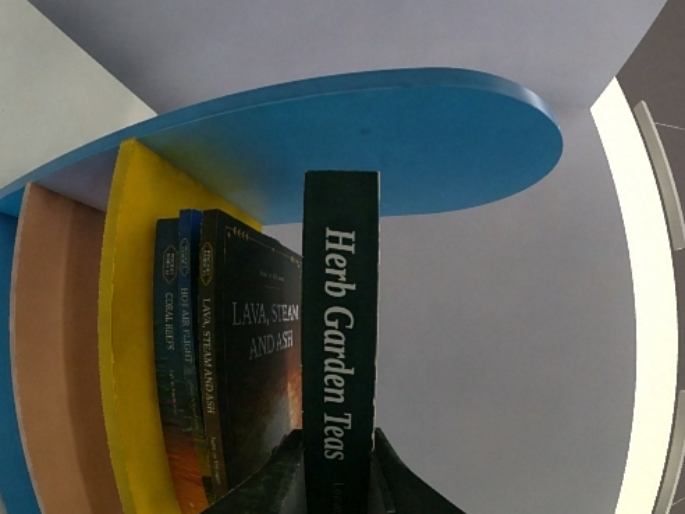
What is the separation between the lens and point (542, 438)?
45.1 centimetres

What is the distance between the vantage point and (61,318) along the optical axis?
20.2 centimetres

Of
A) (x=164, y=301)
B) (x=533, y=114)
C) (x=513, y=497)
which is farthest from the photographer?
(x=513, y=497)

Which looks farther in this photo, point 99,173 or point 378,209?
point 99,173

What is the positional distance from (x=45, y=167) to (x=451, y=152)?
301 mm

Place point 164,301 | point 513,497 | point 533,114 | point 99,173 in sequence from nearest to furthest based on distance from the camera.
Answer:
point 533,114 → point 164,301 → point 99,173 → point 513,497

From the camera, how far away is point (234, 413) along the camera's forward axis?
14.5 cm

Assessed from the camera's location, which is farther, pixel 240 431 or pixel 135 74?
pixel 135 74

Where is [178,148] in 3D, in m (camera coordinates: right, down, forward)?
(-0.098, -0.065, 0.171)

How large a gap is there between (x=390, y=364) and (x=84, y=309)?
45.4cm

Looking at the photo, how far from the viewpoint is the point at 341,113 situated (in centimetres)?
15.1

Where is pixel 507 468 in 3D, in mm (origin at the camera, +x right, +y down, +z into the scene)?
(301, 385, 451)

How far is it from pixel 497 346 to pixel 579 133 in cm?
49.3

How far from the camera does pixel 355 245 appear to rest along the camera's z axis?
96mm

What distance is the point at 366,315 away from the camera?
9.5cm

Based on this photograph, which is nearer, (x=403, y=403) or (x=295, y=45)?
(x=295, y=45)

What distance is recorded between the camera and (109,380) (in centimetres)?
12.9

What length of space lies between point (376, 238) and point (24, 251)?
0.881 feet

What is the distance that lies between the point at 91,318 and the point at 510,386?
605 mm

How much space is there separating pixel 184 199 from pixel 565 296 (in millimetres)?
602

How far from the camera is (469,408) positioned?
48.8cm

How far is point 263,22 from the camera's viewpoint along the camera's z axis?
0.392m

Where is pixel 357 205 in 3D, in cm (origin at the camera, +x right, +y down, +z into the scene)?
(0.4, -1.6, 9.7)
